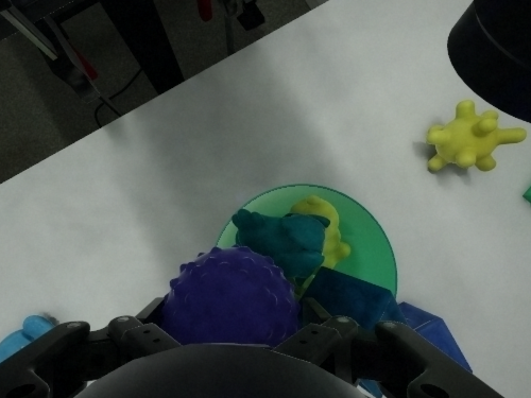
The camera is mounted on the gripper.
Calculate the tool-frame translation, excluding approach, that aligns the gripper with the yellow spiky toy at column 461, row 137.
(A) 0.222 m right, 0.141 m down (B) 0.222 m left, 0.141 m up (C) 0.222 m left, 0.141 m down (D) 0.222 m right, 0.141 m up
D
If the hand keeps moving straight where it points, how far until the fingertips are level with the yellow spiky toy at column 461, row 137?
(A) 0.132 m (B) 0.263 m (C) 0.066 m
C
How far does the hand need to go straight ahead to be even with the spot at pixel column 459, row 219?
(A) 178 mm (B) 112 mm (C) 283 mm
B
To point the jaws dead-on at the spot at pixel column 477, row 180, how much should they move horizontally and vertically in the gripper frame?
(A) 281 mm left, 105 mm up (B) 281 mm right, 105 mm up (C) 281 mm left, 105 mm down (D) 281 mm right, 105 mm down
B
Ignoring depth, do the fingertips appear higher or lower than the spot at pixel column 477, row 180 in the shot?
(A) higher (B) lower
B
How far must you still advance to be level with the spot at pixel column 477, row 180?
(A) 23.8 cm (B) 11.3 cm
B
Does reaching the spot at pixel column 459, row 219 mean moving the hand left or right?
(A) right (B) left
A
